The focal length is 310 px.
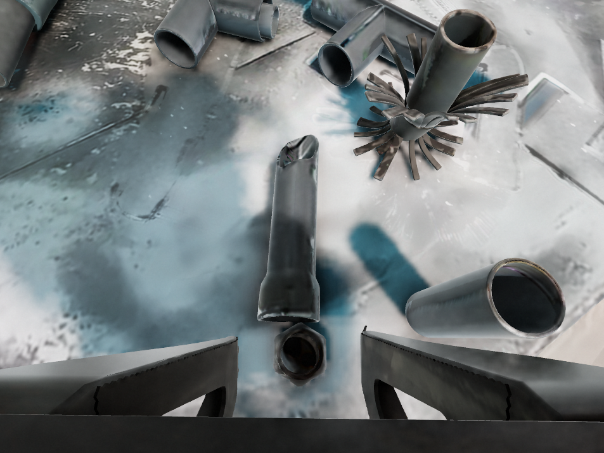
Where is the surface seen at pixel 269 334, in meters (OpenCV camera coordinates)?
(-0.016, 0.052, 0.147)

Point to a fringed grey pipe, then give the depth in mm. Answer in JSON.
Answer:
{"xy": [440, 94], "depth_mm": 130}

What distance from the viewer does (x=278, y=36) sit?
8.38 inches

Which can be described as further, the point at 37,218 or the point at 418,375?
the point at 37,218

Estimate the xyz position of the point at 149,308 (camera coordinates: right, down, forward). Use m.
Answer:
(-0.074, 0.040, 0.151)

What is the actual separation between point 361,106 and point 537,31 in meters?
0.146

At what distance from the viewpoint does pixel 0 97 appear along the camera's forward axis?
0.193 meters

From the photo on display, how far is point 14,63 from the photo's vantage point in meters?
0.185

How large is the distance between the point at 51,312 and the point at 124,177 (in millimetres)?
77

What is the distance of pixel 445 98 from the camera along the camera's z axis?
0.132 meters

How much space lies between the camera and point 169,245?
0.530 feet

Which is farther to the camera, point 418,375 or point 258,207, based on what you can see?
point 258,207

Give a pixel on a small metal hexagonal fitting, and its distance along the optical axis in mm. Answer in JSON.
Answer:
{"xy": [306, 346], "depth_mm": 144}

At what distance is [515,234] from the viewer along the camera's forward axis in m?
0.165

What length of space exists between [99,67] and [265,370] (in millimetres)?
217

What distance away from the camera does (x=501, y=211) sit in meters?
0.169

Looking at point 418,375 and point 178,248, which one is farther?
point 178,248

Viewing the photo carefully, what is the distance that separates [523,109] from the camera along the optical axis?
0.633ft

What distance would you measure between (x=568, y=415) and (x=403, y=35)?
0.672 feet
